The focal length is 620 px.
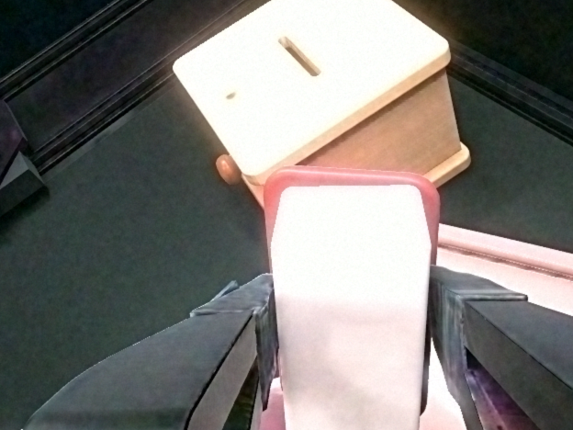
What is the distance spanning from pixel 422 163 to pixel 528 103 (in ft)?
0.295

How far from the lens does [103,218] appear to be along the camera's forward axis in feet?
1.852

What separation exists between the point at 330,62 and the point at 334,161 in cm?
6.4

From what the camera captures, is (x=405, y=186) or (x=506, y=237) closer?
(x=405, y=186)

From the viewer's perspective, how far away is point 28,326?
0.517m

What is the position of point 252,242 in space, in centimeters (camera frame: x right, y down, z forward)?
(-2.7, 2.1, 48.7)

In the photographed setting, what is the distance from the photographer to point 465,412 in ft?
0.390

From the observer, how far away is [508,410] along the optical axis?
4.37 inches

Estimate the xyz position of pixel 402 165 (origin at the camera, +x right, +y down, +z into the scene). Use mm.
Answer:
(81, -34, 435)

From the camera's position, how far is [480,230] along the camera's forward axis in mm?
422

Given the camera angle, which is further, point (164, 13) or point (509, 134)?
point (164, 13)

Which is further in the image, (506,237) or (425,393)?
(506,237)

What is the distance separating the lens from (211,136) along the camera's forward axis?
57.9 cm

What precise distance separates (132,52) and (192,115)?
162 millimetres

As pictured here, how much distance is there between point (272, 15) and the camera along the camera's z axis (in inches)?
18.10

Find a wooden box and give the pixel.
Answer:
(337,92)

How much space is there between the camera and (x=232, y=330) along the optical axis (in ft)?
0.339

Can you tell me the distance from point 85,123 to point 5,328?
8.52 inches
